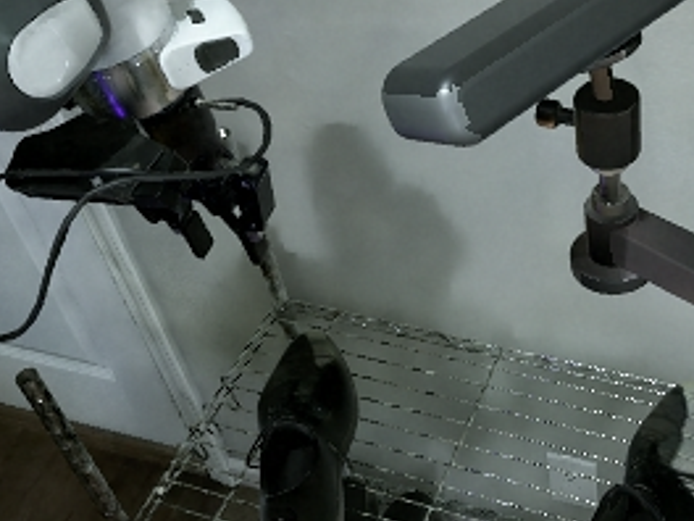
<question>Camera-to-black shoe at pixel (692, 448) range?
A. 0.77 meters
B. 1.09 meters</question>
<answer>B</answer>
<question>Please estimate how far the black shoe at pixel (692, 448) lies from the wire shelf rack at pixel (287, 322).
A. 0.29 meters
B. 1.26 meters
C. 0.61 meters</question>
<answer>C</answer>
<question>Tell me how far into the scene the spot at (387, 269) sits, measured from the camera.
A. 0.78 meters
B. 1.38 meters</question>
<answer>B</answer>
<question>Is the wire shelf rack at pixel (287, 322) more in the foreground than the spot at (169, 401)?
A. No
B. Yes</question>
<answer>B</answer>
<question>Could you estimate how far the spot at (46, 403) is from the camera?
A. 2.34 meters
B. 1.07 meters
C. 5.15 meters
D. 11.33 meters</question>
<answer>B</answer>
